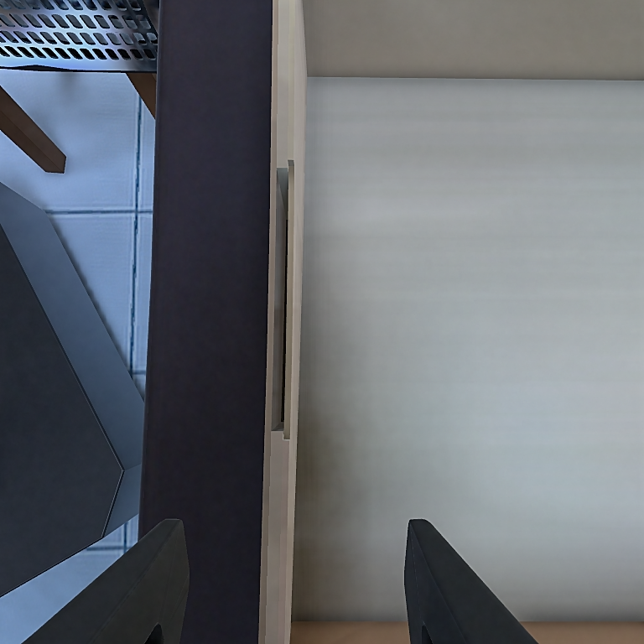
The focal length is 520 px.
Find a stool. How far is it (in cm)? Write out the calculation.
Position in the image: (30, 131)
Endpoints: (16, 144), (36, 124)
Size in pixels = √((36 - 16)² + (144 - 124)²) = 28 px
Actual size ≈ 4.7 cm
Depth = focal length · actual size / size in pixels = 520 · 4.7 / 28 = 87.3 cm
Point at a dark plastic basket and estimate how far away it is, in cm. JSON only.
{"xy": [112, 61], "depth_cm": 55.2}
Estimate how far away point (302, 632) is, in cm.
16.8
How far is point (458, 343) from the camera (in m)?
0.189
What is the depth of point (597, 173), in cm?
19.8
